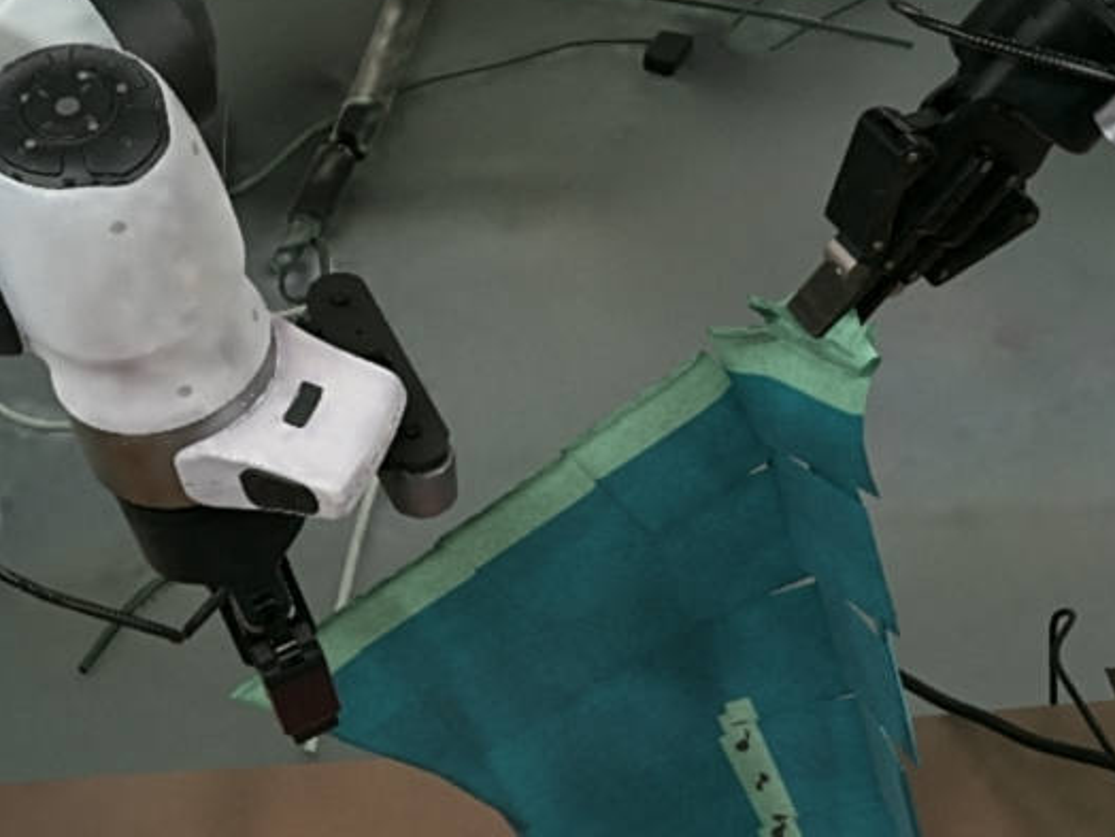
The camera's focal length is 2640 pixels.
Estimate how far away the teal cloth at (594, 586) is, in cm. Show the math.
True span ≈ 24.6 cm
Endpoints: (336, 609), (880, 562)
Span in the image = sqrt((880 - 336)^2 + (609 - 562)^2) = 546 px
Depth = focal length * true span / span in the image = 2640 * 24.6 / 546 = 118.9 cm
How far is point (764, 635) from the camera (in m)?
1.285
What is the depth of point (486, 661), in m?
1.241
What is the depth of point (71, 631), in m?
2.817
